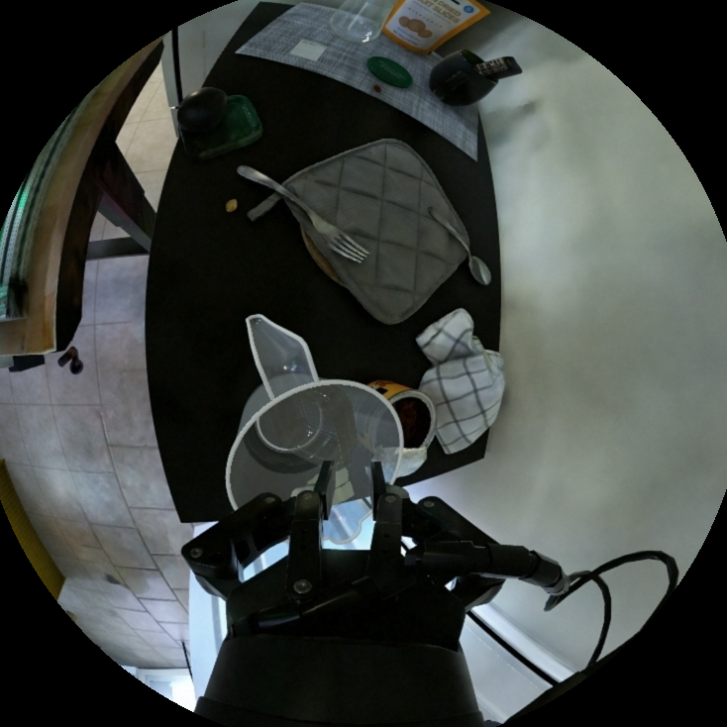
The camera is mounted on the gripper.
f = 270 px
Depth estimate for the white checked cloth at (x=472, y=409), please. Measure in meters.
Roughly 0.326 m.

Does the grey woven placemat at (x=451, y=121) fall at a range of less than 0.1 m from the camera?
No

